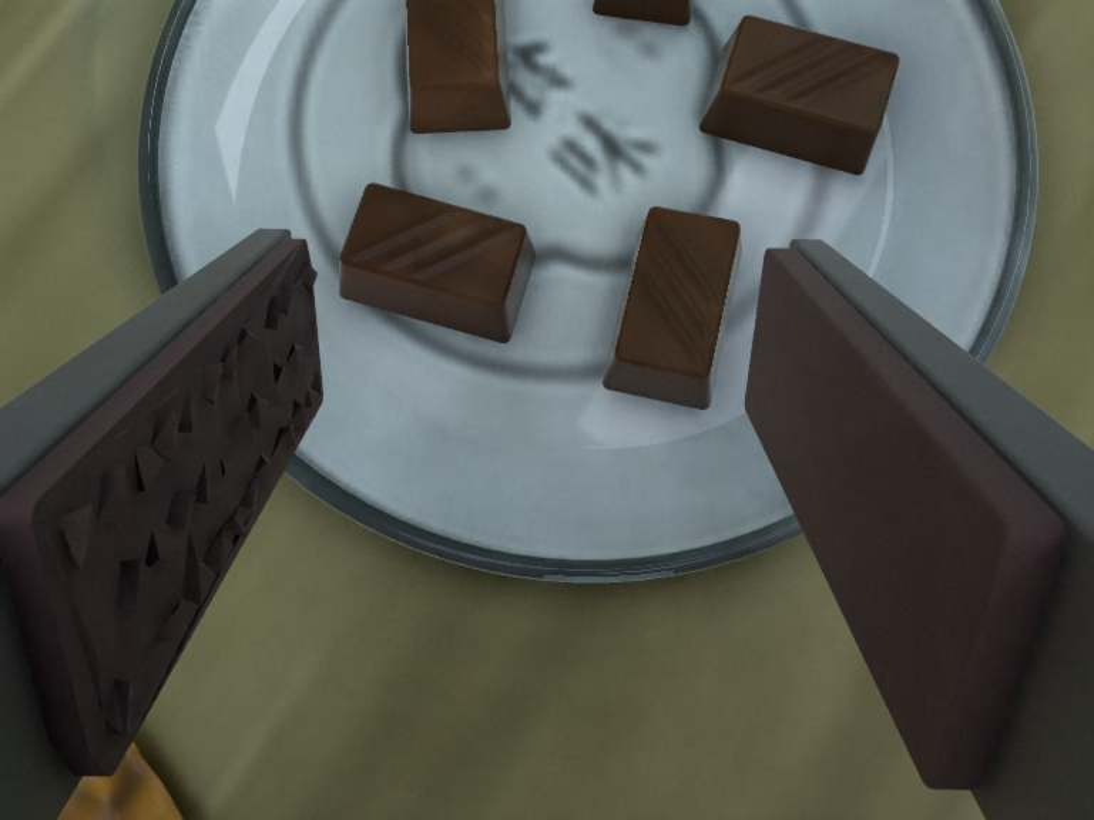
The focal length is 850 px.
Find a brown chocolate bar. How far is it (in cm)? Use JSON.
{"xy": [459, 244], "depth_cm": 16.3}
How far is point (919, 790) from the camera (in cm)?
16.3
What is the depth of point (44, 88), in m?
0.194
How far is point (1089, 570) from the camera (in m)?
0.041
